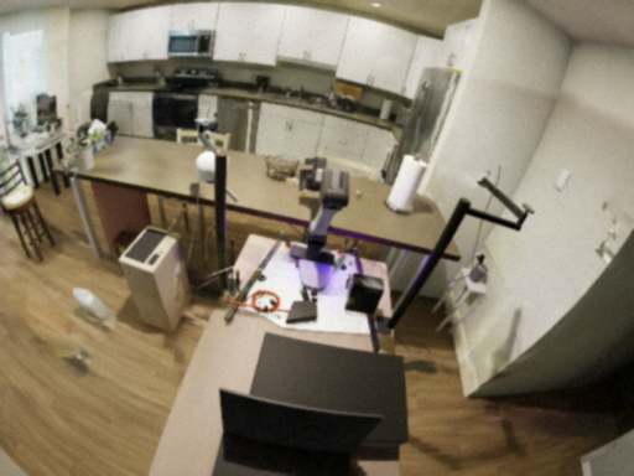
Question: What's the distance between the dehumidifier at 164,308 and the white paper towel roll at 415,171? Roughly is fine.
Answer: 1.6 m.

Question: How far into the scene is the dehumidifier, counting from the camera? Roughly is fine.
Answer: 1.4 m.

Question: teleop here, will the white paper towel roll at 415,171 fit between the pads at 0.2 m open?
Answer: Yes.

